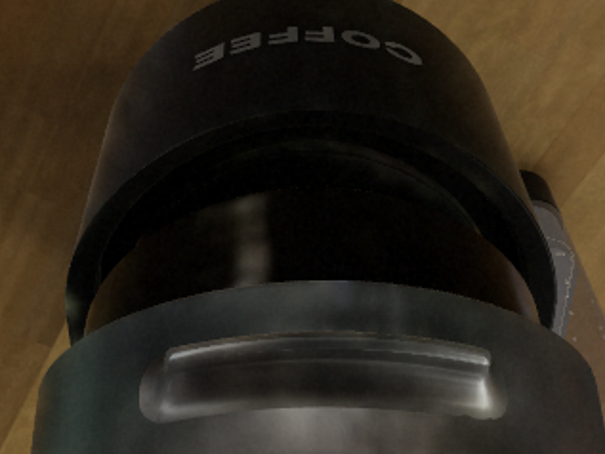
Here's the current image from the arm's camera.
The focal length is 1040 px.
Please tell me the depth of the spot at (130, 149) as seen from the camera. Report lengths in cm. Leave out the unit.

24.6

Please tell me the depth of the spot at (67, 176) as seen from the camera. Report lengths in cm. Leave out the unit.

55.0

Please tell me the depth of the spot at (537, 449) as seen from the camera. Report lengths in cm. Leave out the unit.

17.7

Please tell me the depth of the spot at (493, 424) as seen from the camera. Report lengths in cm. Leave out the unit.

17.3

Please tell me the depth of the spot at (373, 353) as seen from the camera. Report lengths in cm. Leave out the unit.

16.3

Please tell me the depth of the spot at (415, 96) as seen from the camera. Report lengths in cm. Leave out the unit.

24.2

